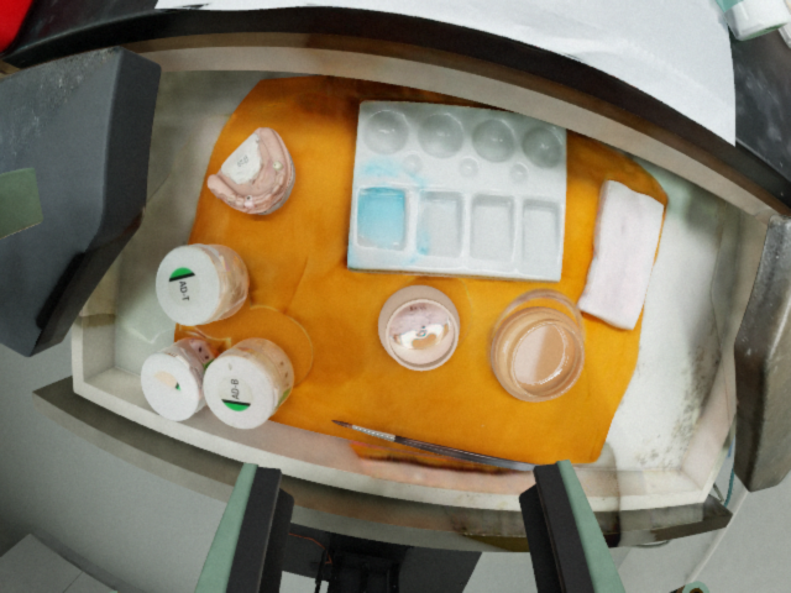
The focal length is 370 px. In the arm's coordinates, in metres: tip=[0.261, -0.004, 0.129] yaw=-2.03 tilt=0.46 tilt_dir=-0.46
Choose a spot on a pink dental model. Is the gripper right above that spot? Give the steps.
Pink dental model: at (261, 178)
Going straight down, the gripper lands at: (401, 344)
Offset right in the picture ≈ -0.102 m
Offset up in the picture ≈ 0.126 m
Picture right, in the arm's axes = (cos(yaw), sin(yaw)) = (cos(-2.03), sin(-2.03)) = (-0.443, -0.896)
Picture up, in the arm's axes = (-sin(yaw), cos(yaw)) = (0.896, -0.443)
Move = offset right × picture right + offset up × picture up = -0.102 × (-0.443, -0.896) + 0.126 × (0.896, -0.443) = (0.158, 0.036) m
New position = tip + move = (0.261, -0.004) + (0.158, 0.036) = (0.419, 0.032) m
Distance to move = √(0.158² + 0.036²) = 0.162 m
Lined up (within 0.02 m)? 0.162 ≥ 0.02, so no
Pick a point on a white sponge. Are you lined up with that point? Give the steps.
White sponge: at (619, 226)
Going straight down, the gripper lands at: (401, 344)
Offset right in the picture ≈ 0.186 m
Offset up in the picture ≈ 0.097 m
Picture right, in the arm's axes = (cos(yaw), sin(yaw)) = (cos(-2.03), sin(-2.03)) = (-0.443, -0.896)
Picture up, in the arm's axes = (-sin(yaw), cos(yaw)) = (0.896, -0.443)
Move = offset right × picture right + offset up × picture up = 0.186 × (-0.443, -0.896) + 0.097 × (0.896, -0.443) = (0.005, -0.210) m
New position = tip + move = (0.261, -0.004) + (0.005, -0.210) = (0.266, -0.214) m
Distance to move = √(0.005² + (-0.210)²) = 0.210 m
Lined up (within 0.02 m)? 0.210 ≥ 0.02, so no
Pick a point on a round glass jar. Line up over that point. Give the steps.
Round glass jar: at (534, 347)
Going straight down, the gripper lands at: (401, 344)
Offset right in the picture ≈ 0.108 m
Offset up in the picture ≈ -0.006 m
Picture right, in the arm's axes = (cos(yaw), sin(yaw)) = (cos(-2.03), sin(-2.03)) = (-0.443, -0.896)
Picture up, in the arm's axes = (-sin(yaw), cos(yaw)) = (0.896, -0.443)
Move = offset right × picture right + offset up × picture up = 0.108 × (-0.443, -0.896) + (-0.006) × (0.896, -0.443) = (-0.053, -0.094) m
New position = tip + move = (0.261, -0.004) + (-0.053, -0.094) = (0.208, -0.098) m
Distance to move = √((-0.053)² + (-0.094)²) = 0.108 m
Lined up before the move (within 0.02 m)? 0.108 ≥ 0.02, so no
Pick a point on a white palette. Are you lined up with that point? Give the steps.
White palette: at (504, 189)
Going straight down, the gripper lands at: (401, 344)
Offset right in the picture ≈ 0.077 m
Offset up in the picture ≈ 0.117 m
Picture right, in the arm's axes = (cos(yaw), sin(yaw)) = (cos(-2.03), sin(-2.03)) = (-0.443, -0.896)
Picture up, in the arm's axes = (-sin(yaw), cos(yaw)) = (0.896, -0.443)
Move = offset right × picture right + offset up × picture up = 0.077 × (-0.443, -0.896) + 0.117 × (0.896, -0.443) = (0.071, -0.121) m
New position = tip + move = (0.261, -0.004) + (0.071, -0.121) = (0.332, -0.125) m
Distance to move = √(0.071² + (-0.121)²) = 0.140 m
Lined up (within 0.02 m)? 0.140 ≥ 0.02, so no
